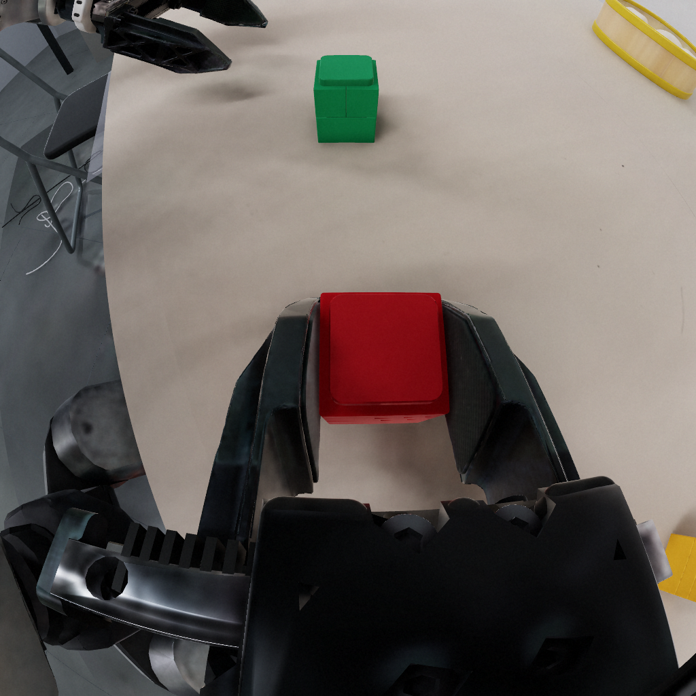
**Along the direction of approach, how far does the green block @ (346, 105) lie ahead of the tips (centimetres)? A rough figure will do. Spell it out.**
Eleven centimetres

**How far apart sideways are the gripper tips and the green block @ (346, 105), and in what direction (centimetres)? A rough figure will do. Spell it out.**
Left: one centimetre

